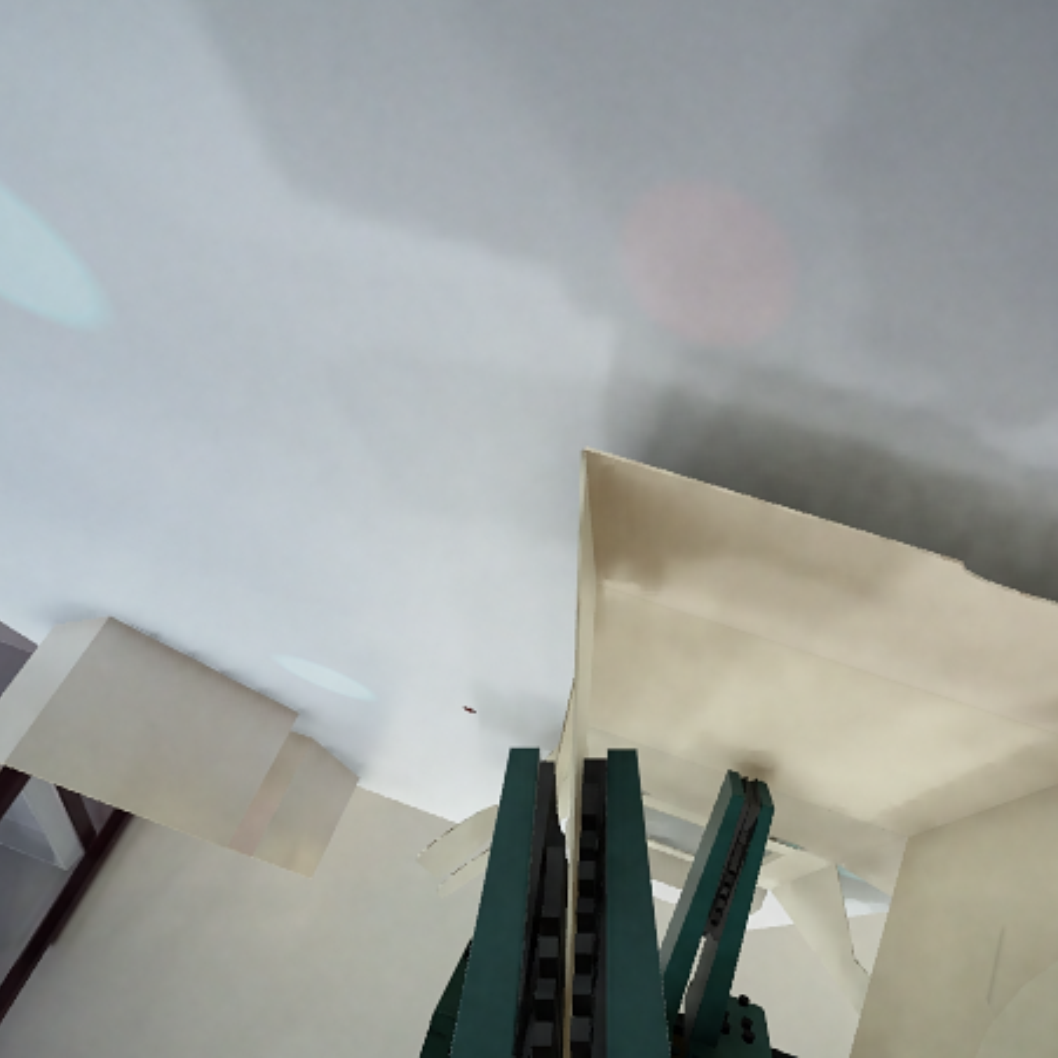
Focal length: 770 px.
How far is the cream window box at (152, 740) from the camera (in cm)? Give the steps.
True span ~ 15.6 cm
Edges: (19, 672), (255, 793)
Span in pixels = sqrt((255 - 19)**2 + (793 - 672)**2) = 265 px
Distance from the camera = focal length * true span / span in pixels = 770 * 15.6 / 265 = 45.3 cm
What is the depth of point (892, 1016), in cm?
21.8
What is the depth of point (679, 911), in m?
0.255
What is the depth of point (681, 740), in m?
0.259
